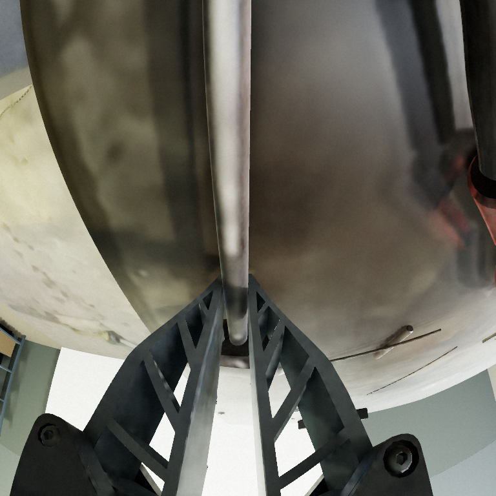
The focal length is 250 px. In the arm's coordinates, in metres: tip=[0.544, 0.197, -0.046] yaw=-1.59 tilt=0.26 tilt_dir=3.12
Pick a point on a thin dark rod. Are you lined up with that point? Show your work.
Thin dark rod: pixel (422, 336)
Going straight down, the gripper lands at: (238, 268)
Error right in the image: about 0.126 m
Error up in the image: about -0.069 m
Image right, in the arm's axes = (cos(yaw), sin(yaw)) = (cos(-1.59), sin(-1.59)) = (-0.019, -1.000)
Image up, in the arm's axes = (-sin(yaw), cos(yaw)) = (1.000, -0.019)
Move = error right * image right + error up * image up = 0.126 * (-0.019, -1.000) + (-0.069) * (1.000, -0.019) = (-0.071, -0.125) m
Target = tip + move = (0.544, 0.197) + (-0.071, -0.125) = (0.473, 0.072) m
Distance to move = sqrt((-0.071)^2 + (-0.125)^2) = 0.144 m
Lined up (within 0.02 m)? 0.144 >= 0.02, so no
